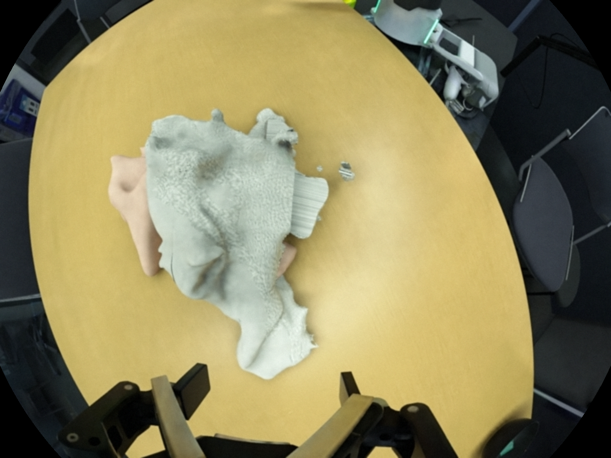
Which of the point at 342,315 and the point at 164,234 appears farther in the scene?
the point at 342,315

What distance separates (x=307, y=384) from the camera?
0.26m

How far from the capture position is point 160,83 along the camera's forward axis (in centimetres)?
30.2

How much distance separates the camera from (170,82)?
30.2 cm

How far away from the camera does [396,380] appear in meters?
0.26

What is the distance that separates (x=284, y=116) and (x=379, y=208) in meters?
0.18

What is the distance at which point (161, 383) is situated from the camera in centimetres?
7.5

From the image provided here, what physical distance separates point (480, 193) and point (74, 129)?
81.2 centimetres

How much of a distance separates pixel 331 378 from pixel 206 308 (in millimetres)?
189

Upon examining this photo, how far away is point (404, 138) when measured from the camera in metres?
0.30

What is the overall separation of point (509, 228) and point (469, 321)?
1.70 meters

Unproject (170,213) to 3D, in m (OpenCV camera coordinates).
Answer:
(-0.111, -0.013, 0.167)

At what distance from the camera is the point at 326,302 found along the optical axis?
272mm

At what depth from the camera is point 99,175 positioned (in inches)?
11.07

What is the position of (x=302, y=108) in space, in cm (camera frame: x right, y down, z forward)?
(-0.4, -17.3, 29.9)

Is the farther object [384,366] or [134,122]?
[134,122]

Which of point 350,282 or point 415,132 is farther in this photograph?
point 415,132
